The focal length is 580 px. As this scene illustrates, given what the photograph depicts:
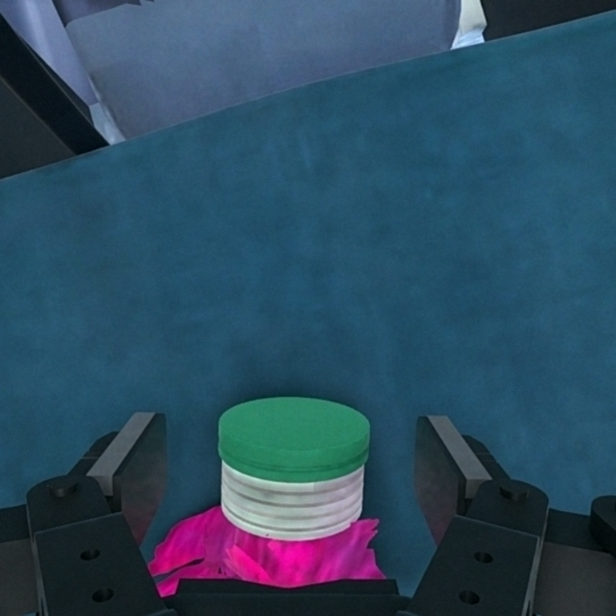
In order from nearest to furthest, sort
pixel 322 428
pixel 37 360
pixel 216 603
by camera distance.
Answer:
1. pixel 216 603
2. pixel 322 428
3. pixel 37 360

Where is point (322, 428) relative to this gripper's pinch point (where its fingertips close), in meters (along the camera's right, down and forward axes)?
(0.008, -0.005, 0.005)

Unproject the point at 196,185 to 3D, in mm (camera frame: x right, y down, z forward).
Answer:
(-35, -39, 185)

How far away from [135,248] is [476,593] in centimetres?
14.7

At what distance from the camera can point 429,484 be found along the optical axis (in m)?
0.135

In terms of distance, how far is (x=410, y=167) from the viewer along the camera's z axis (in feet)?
0.612

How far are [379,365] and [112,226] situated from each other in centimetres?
9.6

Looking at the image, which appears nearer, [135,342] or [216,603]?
[216,603]

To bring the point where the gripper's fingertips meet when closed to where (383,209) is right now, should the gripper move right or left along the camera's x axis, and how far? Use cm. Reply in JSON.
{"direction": "right", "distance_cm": 2.9}

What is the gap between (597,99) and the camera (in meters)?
0.188

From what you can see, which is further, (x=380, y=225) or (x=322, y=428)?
(x=380, y=225)

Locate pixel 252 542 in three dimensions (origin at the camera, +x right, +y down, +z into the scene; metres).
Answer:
(-0.015, 0.062, 0.152)

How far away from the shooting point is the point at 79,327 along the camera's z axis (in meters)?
0.183

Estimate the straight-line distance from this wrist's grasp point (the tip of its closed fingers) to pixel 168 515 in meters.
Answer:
0.059

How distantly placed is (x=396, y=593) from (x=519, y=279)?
0.424 feet

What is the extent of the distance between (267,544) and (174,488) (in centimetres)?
4.8

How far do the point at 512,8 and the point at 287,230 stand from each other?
0.390m

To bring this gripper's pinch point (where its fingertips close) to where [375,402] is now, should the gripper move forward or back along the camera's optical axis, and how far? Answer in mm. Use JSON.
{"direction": "forward", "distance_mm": 36}

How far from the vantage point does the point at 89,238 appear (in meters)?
0.184

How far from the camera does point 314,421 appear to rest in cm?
15.9

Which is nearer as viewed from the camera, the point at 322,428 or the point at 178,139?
the point at 322,428

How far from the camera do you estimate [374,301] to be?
0.185m

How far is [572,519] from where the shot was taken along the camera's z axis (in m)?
0.106

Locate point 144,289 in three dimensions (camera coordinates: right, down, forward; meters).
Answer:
(-0.052, -0.006, 0.184)

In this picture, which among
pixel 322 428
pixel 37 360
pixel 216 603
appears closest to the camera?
pixel 216 603

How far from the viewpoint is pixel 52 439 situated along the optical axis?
0.182 m

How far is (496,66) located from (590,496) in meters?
0.141
